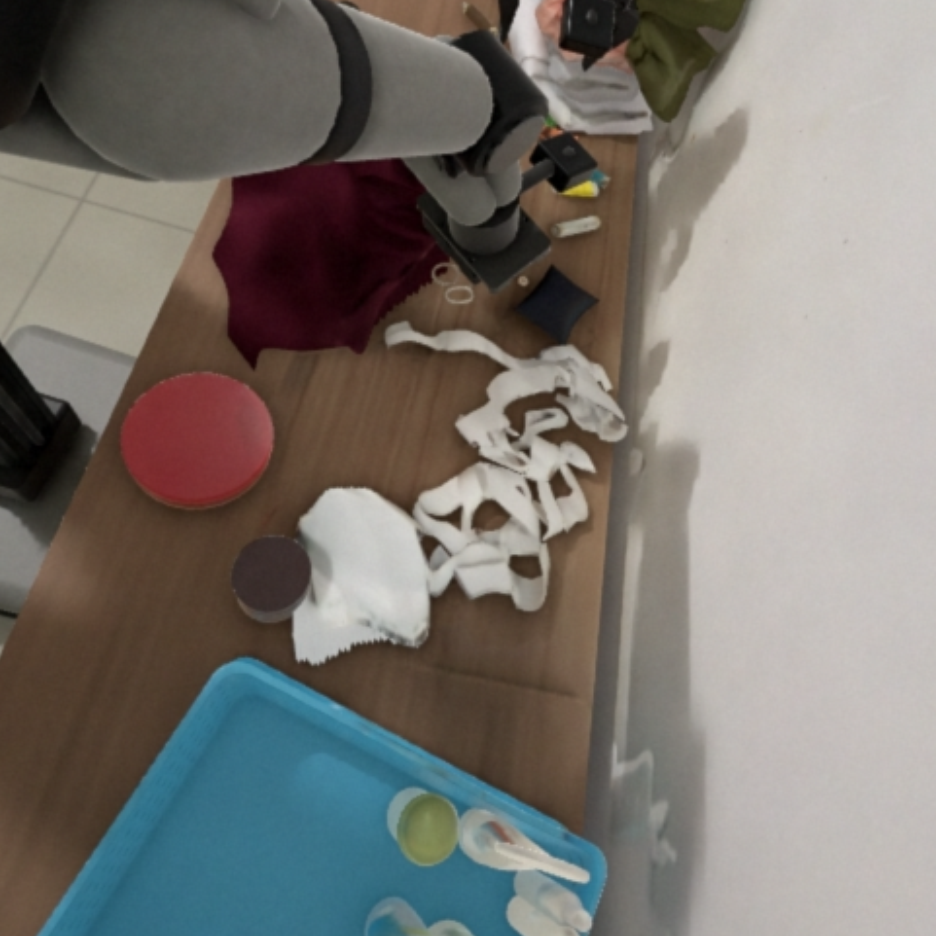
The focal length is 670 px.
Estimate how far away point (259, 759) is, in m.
0.478
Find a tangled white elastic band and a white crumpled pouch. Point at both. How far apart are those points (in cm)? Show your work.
Tangled white elastic band: at (475, 571), depth ≈ 56.0 cm
White crumpled pouch: at (388, 563), depth ≈ 54.9 cm
Difference across the image ≈ 7.1 cm
Depth difference = 56.0 - 54.9 = 1.1 cm
Distance = √(difference across the image² + depth difference²) = √(7.1² + 1.1²) = 7.2 cm
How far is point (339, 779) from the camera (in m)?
0.488
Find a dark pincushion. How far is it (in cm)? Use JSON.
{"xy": [551, 308], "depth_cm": 69.9}
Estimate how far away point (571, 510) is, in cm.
62.2
